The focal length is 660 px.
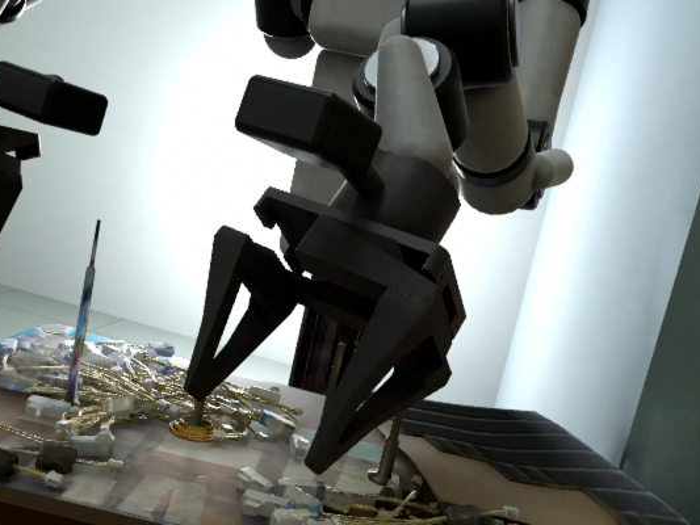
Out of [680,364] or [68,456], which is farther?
[680,364]

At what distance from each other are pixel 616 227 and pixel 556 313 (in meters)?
0.542

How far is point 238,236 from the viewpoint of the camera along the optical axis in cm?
30.6

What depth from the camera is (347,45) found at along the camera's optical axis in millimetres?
824

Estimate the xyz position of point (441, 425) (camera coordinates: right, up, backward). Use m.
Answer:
(0.082, -0.147, -0.595)

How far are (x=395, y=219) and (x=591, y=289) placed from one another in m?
1.300

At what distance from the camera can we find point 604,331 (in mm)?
1277

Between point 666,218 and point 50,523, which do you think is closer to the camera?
point 50,523

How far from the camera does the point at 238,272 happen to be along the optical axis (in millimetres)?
306

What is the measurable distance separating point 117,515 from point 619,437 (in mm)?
882

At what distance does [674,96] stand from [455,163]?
2.783 ft

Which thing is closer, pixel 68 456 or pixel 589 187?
pixel 68 456

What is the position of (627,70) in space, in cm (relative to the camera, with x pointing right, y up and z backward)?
(71.2, 49.5, -172.0)

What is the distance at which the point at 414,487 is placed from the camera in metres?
0.423

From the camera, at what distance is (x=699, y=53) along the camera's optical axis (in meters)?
1.105

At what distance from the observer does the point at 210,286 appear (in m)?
0.306

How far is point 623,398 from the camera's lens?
1.053m
